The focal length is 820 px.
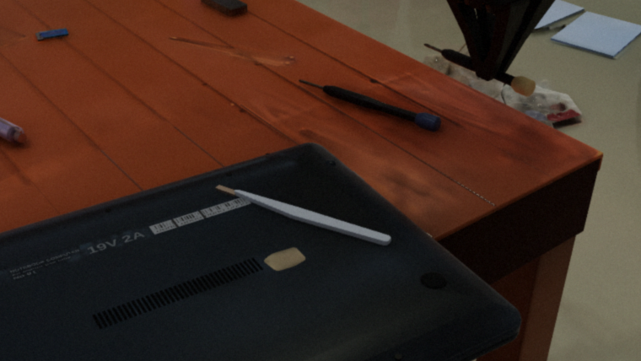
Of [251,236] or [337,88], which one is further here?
[337,88]

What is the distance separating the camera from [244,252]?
462 millimetres

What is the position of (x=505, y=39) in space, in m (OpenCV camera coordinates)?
(0.133, -0.101, 0.586)

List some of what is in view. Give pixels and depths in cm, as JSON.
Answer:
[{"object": "dark flat rectangular panel", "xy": [496, 343], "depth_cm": 42.8}, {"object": "purple screwdriver", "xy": [16, 132], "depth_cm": 59.3}, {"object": "small black handled screwdriver", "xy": [429, 121], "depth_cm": 62.3}, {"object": "notepad", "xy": [597, 38], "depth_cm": 190.5}]

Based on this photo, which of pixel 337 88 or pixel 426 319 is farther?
pixel 337 88

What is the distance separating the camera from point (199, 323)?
1.356ft

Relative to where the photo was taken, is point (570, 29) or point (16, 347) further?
point (570, 29)

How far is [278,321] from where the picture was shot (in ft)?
1.363

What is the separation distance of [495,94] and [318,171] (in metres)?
1.145

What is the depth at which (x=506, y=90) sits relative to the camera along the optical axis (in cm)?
165.2

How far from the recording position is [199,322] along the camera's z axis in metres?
0.414

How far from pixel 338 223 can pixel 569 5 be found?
1776mm

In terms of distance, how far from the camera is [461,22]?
611mm

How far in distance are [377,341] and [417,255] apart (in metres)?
0.074

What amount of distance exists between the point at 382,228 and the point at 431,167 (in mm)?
114

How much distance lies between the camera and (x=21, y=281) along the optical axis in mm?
438

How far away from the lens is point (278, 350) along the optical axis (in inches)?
15.69

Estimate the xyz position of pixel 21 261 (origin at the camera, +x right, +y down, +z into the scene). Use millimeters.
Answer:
(-165, 45, 452)
